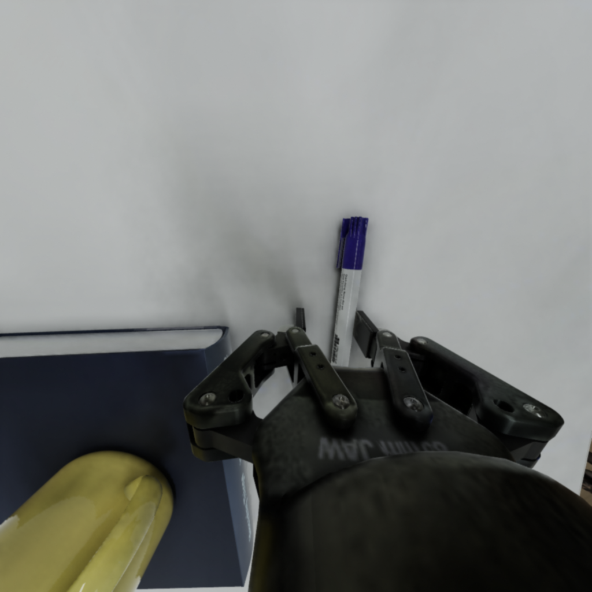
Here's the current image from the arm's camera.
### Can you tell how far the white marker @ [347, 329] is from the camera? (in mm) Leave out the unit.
152

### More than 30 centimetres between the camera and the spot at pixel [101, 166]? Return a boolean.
False

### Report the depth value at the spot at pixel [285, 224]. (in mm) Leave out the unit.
151

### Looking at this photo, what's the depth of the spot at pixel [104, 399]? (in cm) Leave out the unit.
13.4

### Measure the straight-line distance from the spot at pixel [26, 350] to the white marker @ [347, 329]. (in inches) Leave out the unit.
9.5

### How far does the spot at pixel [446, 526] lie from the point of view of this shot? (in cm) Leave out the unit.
2.6

